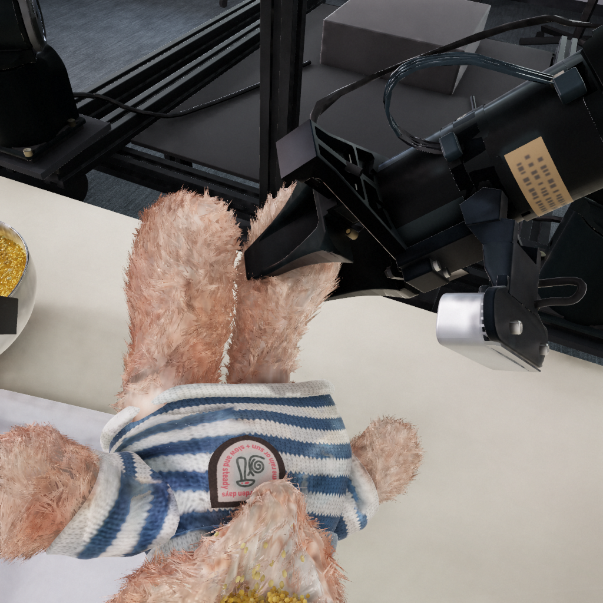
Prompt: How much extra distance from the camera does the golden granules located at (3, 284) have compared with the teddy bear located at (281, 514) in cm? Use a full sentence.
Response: The depth offset of the golden granules located at (3, 284) relative to the teddy bear located at (281, 514) is 18.5cm.

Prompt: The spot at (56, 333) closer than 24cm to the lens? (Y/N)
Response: N

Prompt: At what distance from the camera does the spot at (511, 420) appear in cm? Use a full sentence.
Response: Seen from the camera, the spot at (511, 420) lies at a depth of 39.3cm.

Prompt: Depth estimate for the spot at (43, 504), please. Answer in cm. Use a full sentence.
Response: In this image, the depth of the spot at (43, 504) is roughly 18.9cm.

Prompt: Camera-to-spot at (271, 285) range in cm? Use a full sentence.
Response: Relative to the camera, the spot at (271, 285) sits at a depth of 28.0cm.

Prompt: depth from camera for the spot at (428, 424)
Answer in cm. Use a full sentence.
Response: Looking through the camera, the spot at (428, 424) is about 38.6cm away.

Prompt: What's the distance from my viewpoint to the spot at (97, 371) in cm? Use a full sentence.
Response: Seen from the camera, the spot at (97, 371) lies at a depth of 39.9cm.

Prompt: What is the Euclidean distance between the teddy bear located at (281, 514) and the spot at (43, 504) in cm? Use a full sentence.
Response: The direct distance between the teddy bear located at (281, 514) and the spot at (43, 504) works out to 9.0cm.

